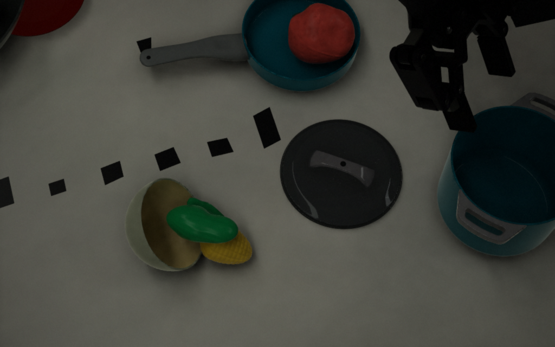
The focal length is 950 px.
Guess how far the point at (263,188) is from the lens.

About 867mm

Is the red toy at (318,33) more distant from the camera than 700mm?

Yep

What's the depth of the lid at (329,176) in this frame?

About 862mm

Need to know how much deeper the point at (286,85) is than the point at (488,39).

About 151mm

